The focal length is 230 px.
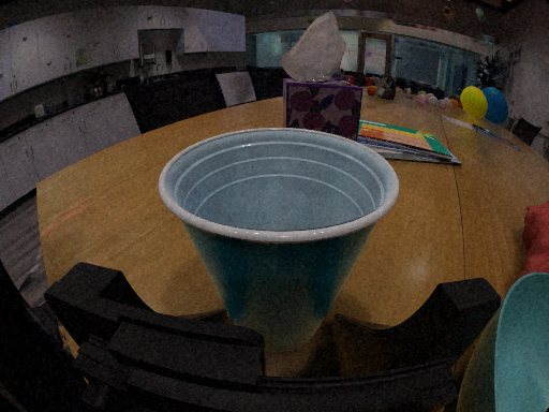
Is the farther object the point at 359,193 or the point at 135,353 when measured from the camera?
the point at 359,193

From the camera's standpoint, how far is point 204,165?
11.6cm

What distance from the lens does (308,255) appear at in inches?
2.54

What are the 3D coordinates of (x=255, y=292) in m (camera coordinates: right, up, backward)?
(-0.007, -0.031, -0.080)

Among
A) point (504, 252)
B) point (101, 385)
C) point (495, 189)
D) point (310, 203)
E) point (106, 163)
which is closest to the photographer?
point (101, 385)

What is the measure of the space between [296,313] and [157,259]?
16.2cm

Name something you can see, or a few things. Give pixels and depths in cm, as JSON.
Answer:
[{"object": "dark brown basket", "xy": [383, 91], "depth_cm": 123.6}, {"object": "teal cup", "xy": [284, 197], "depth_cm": 14.9}, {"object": "grey magazine", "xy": [390, 156], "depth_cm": 40.3}, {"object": "blue grey booklet", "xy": [364, 143], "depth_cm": 43.8}, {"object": "green yellow booklet", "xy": [416, 140], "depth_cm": 46.0}]

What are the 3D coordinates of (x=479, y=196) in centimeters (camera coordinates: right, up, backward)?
(35.4, 1.6, -29.5)

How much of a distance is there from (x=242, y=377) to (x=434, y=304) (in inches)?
1.97

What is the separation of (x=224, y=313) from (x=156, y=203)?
0.20m

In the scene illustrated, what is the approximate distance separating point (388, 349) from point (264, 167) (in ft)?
0.38

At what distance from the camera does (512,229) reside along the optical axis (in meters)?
0.22

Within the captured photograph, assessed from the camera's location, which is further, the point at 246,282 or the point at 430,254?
the point at 430,254

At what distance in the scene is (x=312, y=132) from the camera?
127 mm

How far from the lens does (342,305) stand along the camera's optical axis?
0.533 ft

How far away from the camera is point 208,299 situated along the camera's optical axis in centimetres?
16.7

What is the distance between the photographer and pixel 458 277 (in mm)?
171

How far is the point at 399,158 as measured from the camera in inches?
15.63
